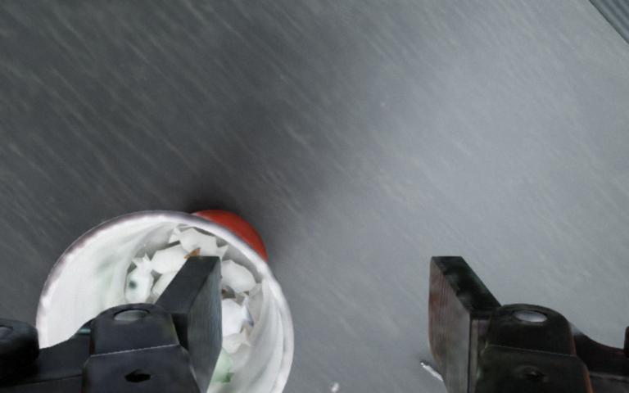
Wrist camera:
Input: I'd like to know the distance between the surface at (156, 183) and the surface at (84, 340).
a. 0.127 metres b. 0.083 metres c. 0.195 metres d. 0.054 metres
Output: c.
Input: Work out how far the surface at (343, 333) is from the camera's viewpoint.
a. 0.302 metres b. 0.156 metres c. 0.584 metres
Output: a.
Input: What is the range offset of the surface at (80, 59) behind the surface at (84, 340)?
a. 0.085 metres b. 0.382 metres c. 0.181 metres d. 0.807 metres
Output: c.
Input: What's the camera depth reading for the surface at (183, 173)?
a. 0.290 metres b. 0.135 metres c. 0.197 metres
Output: a.
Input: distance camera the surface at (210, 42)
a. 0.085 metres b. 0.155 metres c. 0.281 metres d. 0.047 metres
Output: c.
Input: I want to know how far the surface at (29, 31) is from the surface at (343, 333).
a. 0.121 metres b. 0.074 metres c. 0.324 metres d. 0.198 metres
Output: d.
